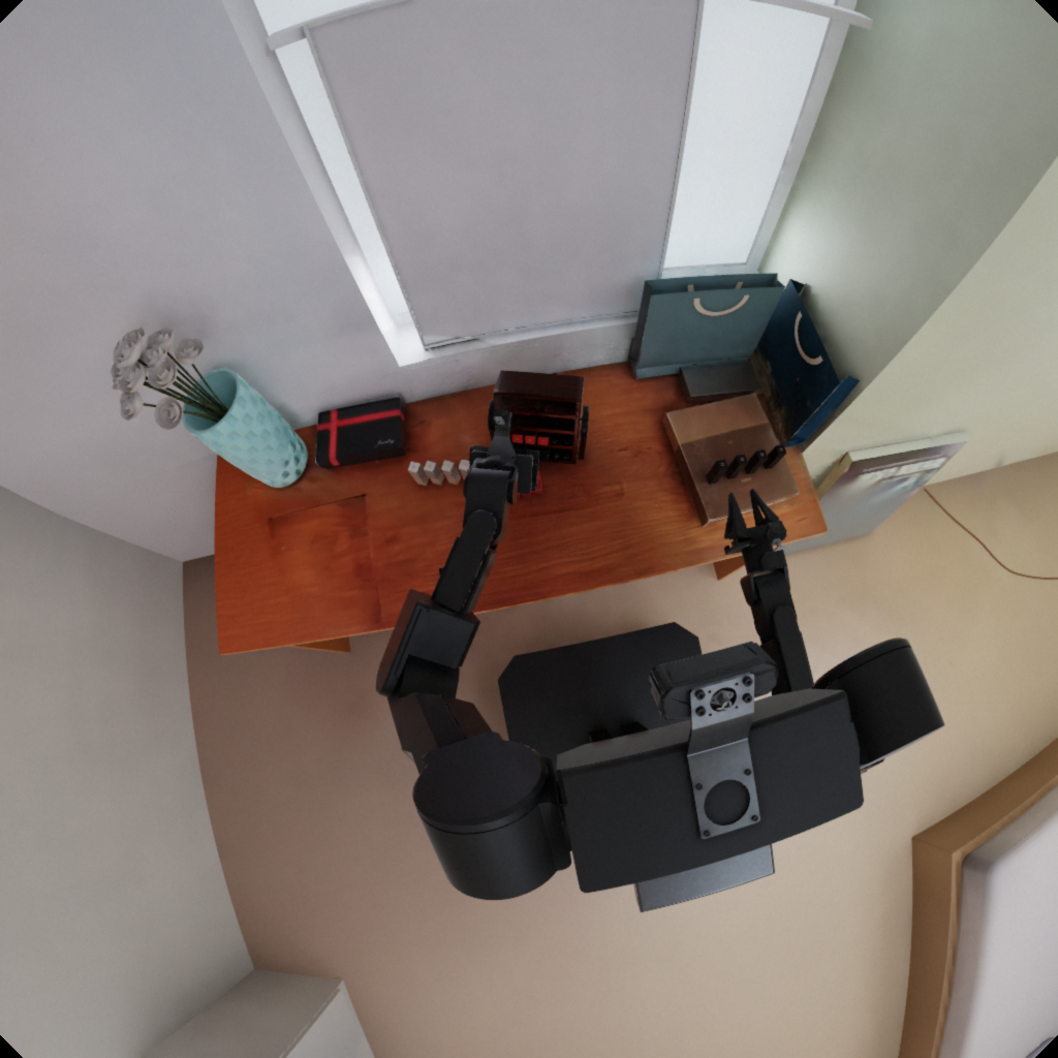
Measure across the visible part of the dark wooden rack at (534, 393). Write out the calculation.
Actual size ≈ 19.3 cm
Edge pixels: (488, 411), (588, 421)
Apparent size = sqrt((588 - 488)^2 + (421 - 411)^2) = 100 px
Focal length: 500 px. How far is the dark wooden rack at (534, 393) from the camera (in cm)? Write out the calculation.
Depth = focal length * actual size / apparent size = 500 * 19.3 / 100 = 96.5 cm
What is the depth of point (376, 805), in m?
1.561
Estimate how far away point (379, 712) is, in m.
1.655
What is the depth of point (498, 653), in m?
1.690
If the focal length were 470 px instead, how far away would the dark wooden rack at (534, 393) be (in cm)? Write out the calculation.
Depth = focal length * actual size / apparent size = 470 * 19.3 / 100 = 90.7 cm
